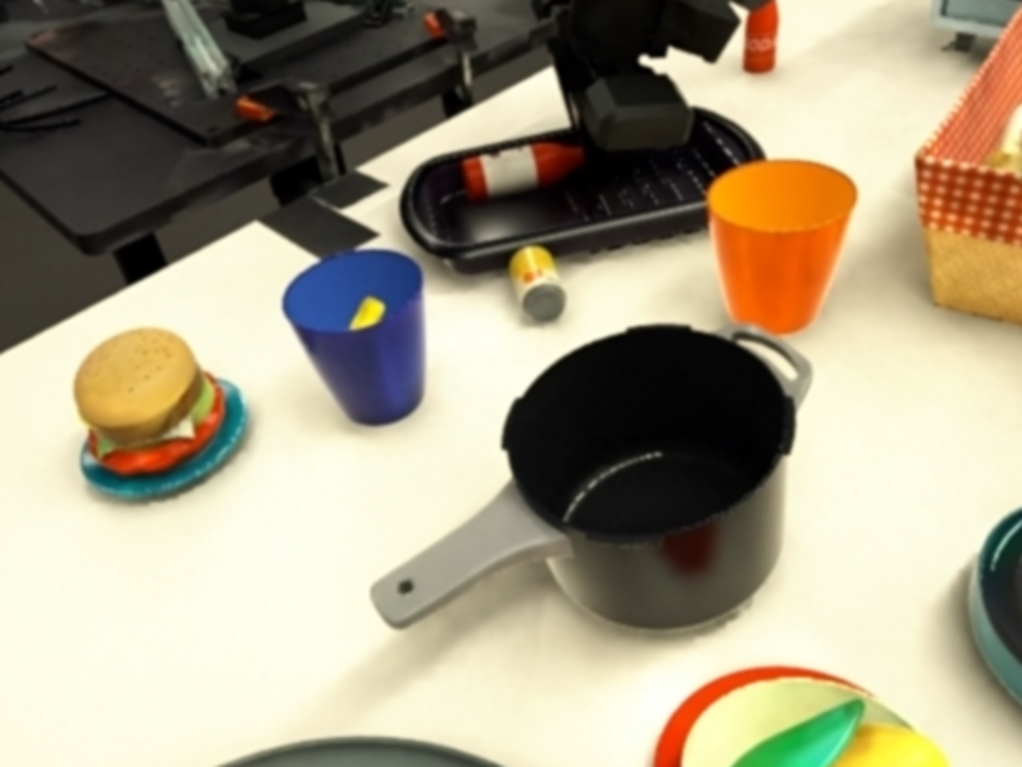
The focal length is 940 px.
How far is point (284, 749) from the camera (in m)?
0.35
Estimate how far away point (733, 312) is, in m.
0.55
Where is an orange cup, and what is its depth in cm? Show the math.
Position in the image: (784, 248)
Edges: (708, 219), (838, 262)
Size in pixels = √((838 − 708)² + (262 − 219)²) = 137 px
Actual size ≈ 7.4 cm
Distance from the camera = focal length × actual size / size in pixels = 940 × 7.4 / 137 = 50.8 cm
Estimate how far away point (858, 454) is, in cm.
46.7
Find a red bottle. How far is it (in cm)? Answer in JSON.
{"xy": [511, 174], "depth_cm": 69.2}
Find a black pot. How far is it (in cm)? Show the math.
Position in the image: (696, 494)
Edges: (591, 340), (591, 613)
Size in pixels = 613 − 340 = 273 px
Actual size ≈ 12.0 cm
Distance from the camera = focal length × actual size / size in pixels = 940 × 12.0 / 273 = 41.3 cm
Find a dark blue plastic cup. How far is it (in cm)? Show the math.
Position in the image: (393, 376)
Edges: (354, 249), (354, 423)
Size in pixels = 423 − 249 = 174 px
Actual size ≈ 9.8 cm
Distance from the camera = focal length × actual size / size in pixels = 940 × 9.8 / 174 = 52.9 cm
